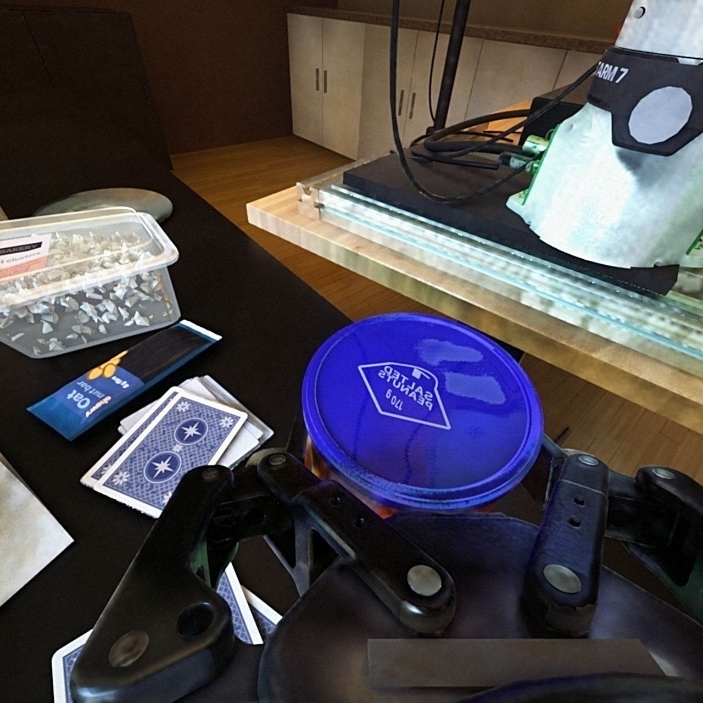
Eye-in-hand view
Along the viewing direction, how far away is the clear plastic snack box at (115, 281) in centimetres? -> about 32.1 centimeters
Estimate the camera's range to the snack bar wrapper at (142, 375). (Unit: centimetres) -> about 29.2 centimeters
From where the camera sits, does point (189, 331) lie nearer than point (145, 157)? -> yes
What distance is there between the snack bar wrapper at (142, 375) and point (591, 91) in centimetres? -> about 43.3 centimeters
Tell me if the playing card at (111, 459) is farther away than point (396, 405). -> yes
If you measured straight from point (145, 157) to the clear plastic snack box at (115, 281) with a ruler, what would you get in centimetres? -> about 53.9 centimeters
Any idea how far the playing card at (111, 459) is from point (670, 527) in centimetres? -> about 29.6 centimeters
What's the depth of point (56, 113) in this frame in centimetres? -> about 89.1 centimeters
